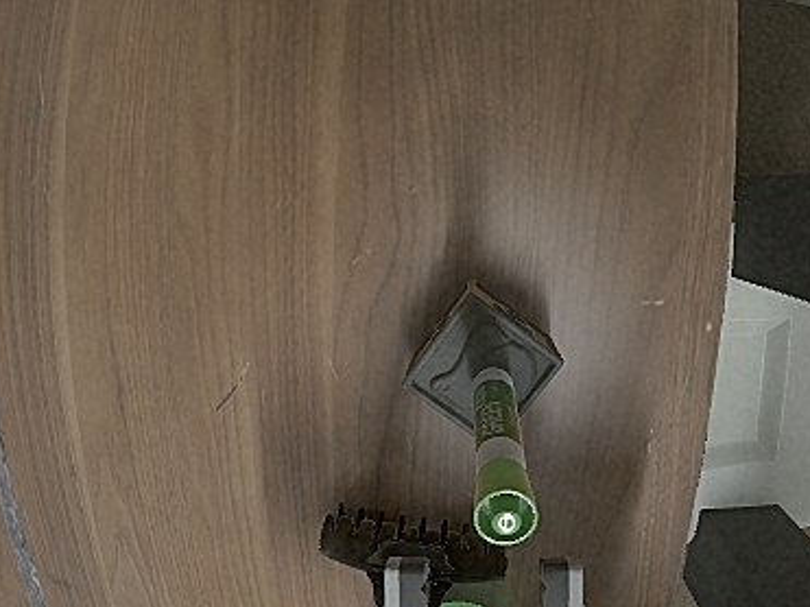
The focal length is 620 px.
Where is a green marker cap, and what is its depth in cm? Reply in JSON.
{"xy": [496, 503], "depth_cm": 16.2}
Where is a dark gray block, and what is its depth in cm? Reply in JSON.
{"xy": [459, 343], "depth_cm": 28.0}
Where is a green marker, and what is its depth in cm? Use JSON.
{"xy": [492, 405], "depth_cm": 22.9}
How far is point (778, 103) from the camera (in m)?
1.121
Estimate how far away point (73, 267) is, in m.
0.325
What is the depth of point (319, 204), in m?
0.319
